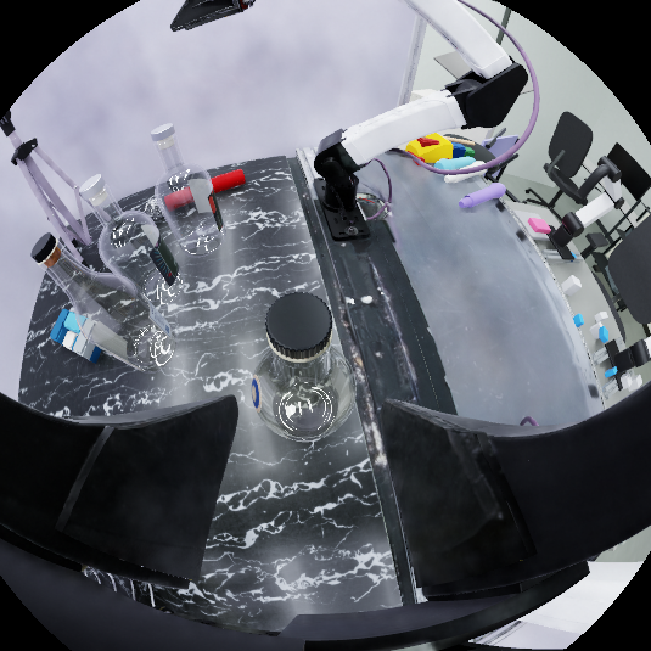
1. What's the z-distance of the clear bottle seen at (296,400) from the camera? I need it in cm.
16.9 cm.
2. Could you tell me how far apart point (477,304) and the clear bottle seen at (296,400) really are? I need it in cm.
40.6 cm.
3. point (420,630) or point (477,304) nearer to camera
Point (420,630).
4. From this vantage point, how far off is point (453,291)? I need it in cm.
44.2 cm.
